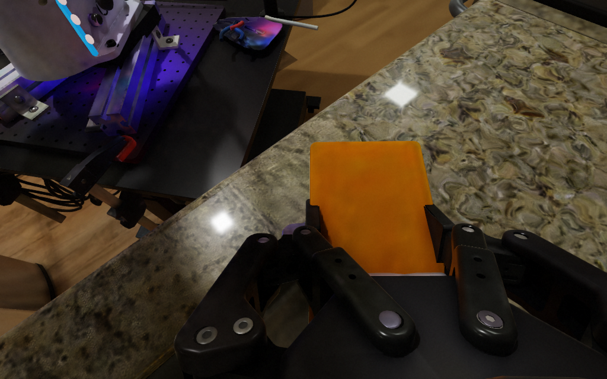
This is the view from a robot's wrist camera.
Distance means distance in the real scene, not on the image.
**Question:** Find the distance between the spot at pixel (123,165) and the spot at pixel (175,62). A rough figure will do.
**Answer:** 22 cm.

**Question:** How far away does the spot at pixel (424,118) sit from the point where this was shot? A rough figure will do.
**Answer:** 27 cm.

**Question:** Check: the spot at pixel (123,165) nearer than 23 cm to camera?
**Answer:** No.

**Question:** Work out how much farther the spot at pixel (520,169) lies from the camera than the spot at pixel (57,349) does. A rough figure will do.
**Answer:** 5 cm.

**Question:** Say which is nearer to the lens: the spot at pixel (175,62) or the spot at pixel (596,196).
**Answer:** The spot at pixel (596,196).

**Question:** How far off is the spot at pixel (481,148) from whoever took this picture? A rough figure will do.
**Answer:** 25 cm.

